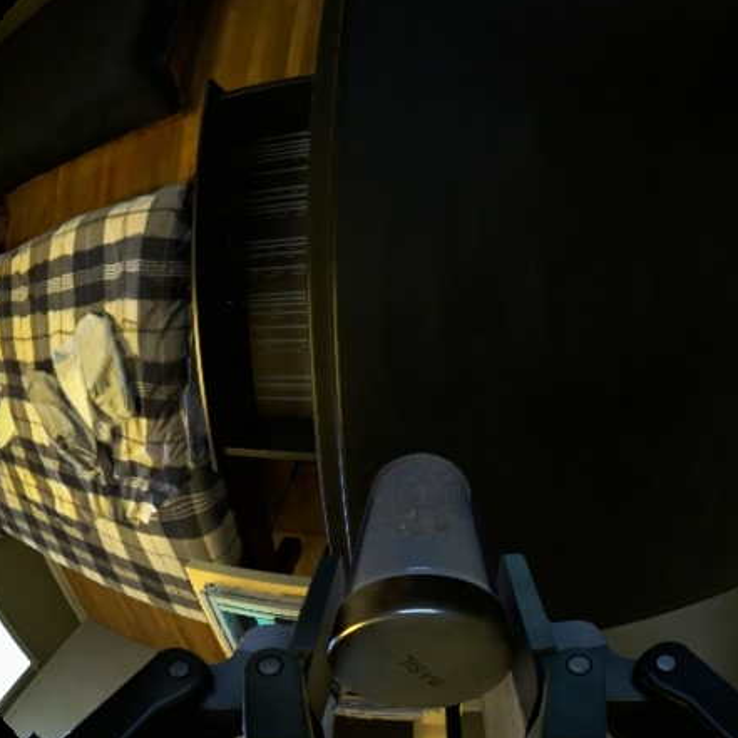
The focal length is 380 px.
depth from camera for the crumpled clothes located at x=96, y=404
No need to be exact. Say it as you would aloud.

Thirty-four inches.

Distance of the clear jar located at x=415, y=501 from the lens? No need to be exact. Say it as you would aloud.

Four inches.

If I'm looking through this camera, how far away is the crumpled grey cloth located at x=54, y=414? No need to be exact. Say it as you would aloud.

Thirty-six inches.

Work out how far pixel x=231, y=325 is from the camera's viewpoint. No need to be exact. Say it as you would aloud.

Twenty-three inches.

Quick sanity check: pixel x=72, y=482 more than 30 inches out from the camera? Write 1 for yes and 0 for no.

1

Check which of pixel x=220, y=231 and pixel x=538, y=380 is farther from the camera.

Pixel x=220, y=231.

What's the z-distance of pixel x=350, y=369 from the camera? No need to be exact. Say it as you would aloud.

Eight inches.

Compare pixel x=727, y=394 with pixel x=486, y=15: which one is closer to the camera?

Pixel x=486, y=15.

